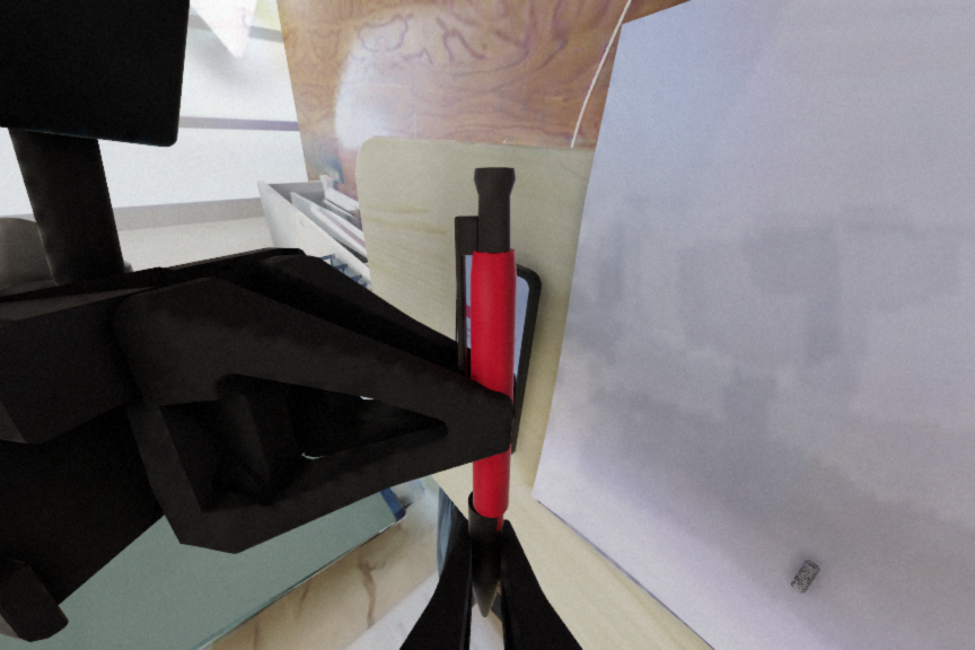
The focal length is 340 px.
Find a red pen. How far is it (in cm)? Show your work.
Pixel: (493, 307)
Edge pixels: (484, 167), (487, 387)
Apparent span = sqrt((487 - 484)^2 + (387 - 167)^2) = 220 px
True span: about 4.7 cm
Depth = focal length * true span / apparent span = 340 * 4.7 / 220 = 7.3 cm
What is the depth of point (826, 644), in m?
0.137
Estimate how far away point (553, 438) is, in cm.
22.6
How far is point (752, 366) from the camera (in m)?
0.127
